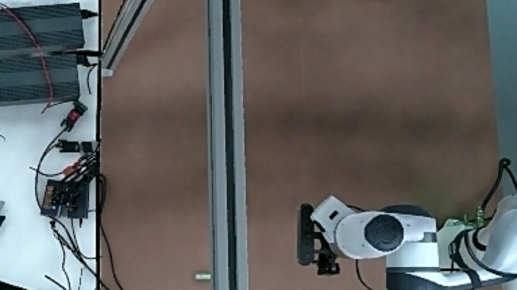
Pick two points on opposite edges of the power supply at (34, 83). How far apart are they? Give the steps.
Physical size: about 12.5 cm
Edge pixels: (32, 56), (36, 103)
Size in the image = sqrt((36 - 32)^2 + (103 - 56)^2) = 47 px
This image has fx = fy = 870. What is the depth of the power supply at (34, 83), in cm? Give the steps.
Depth = focal length * physical size / size in the image = 870 * 12.5 / 47 = 231.4 cm
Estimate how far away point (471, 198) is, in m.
2.515
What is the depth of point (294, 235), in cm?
239.9
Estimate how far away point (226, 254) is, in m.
1.098
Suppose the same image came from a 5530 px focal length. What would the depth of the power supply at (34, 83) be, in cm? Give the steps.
Depth = focal length * physical size / size in the image = 5530 * 12.5 / 47 = 1470.7 cm
